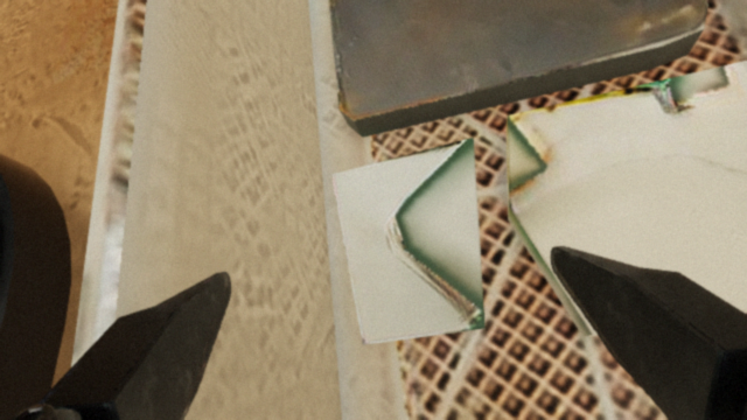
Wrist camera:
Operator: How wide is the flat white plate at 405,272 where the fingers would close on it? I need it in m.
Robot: 0.087 meters
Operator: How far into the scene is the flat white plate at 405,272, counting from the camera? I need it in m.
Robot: 0.273 meters
